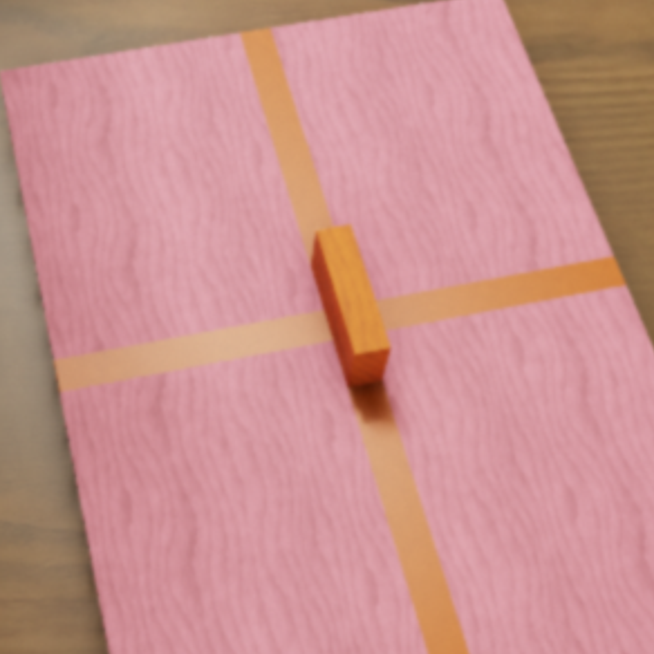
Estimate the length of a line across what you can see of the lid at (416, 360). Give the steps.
Real size ≈ 22.9 cm
Edge pixels: (67, 430), (640, 316)
Apparent size = √((640 − 67)² + (430 − 316)²) = 584 px
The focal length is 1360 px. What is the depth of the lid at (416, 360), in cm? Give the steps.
Distance from the camera = focal length × real size / apparent size = 1360 × 22.9 / 584 = 53.3 cm
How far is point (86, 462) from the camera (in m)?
0.504
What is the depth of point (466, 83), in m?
0.593
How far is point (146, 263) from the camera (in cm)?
54.6
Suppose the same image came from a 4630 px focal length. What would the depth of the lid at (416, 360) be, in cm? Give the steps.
Distance from the camera = focal length × real size / apparent size = 4630 × 22.9 / 584 = 181.6 cm
